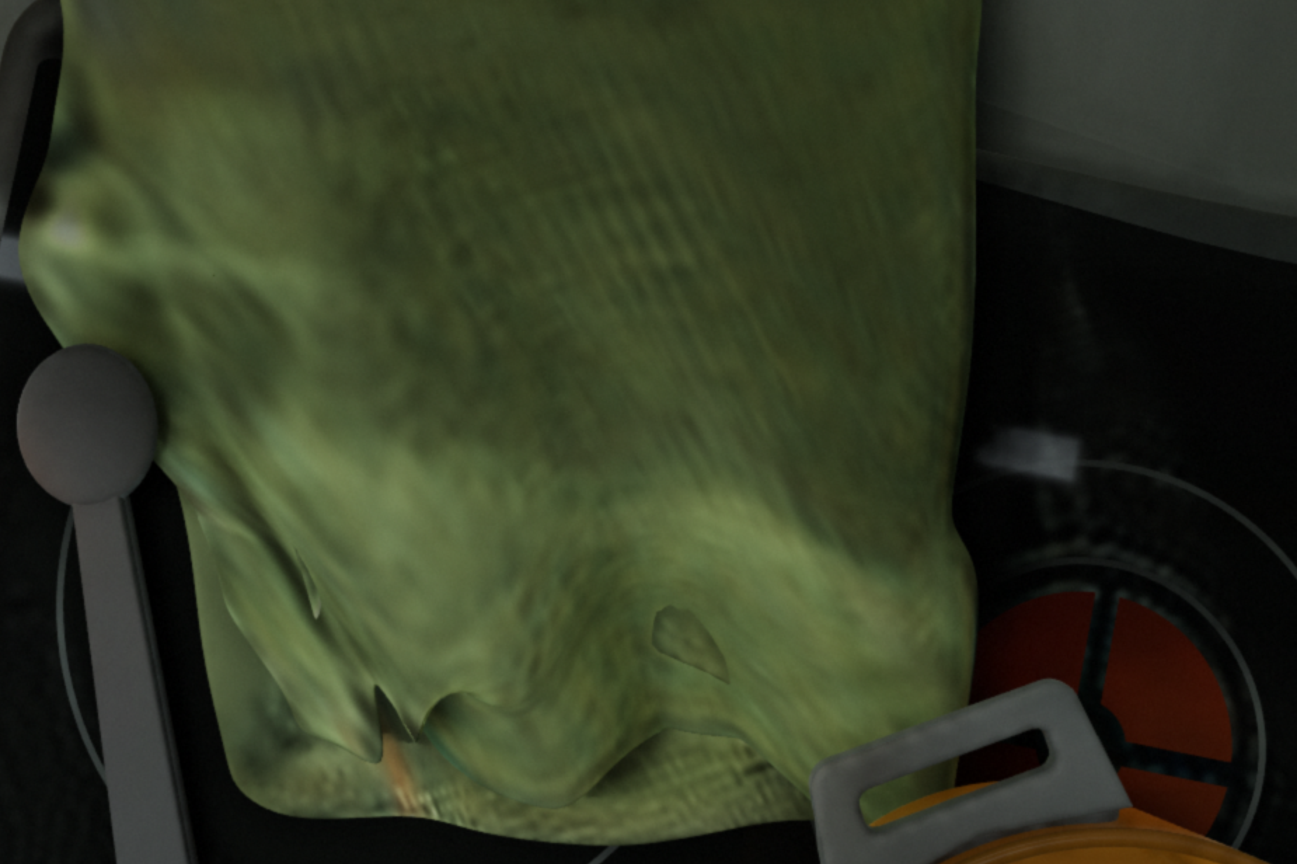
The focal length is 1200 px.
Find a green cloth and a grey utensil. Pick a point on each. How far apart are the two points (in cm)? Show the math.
Green cloth: at (705, 159), depth ≈ 18.8 cm
Grey utensil: at (100, 435), depth ≈ 18.9 cm
Offset across the image ≈ 10.5 cm
Depth offset = 18.9 - 18.8 = 0.1 cm
Total distance = √(offset across the image² + depth offset²) = √(10.5² + 0.1²) = 10.5 cm
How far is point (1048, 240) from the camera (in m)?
0.198
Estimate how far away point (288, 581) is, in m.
0.189
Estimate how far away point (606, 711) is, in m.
0.182
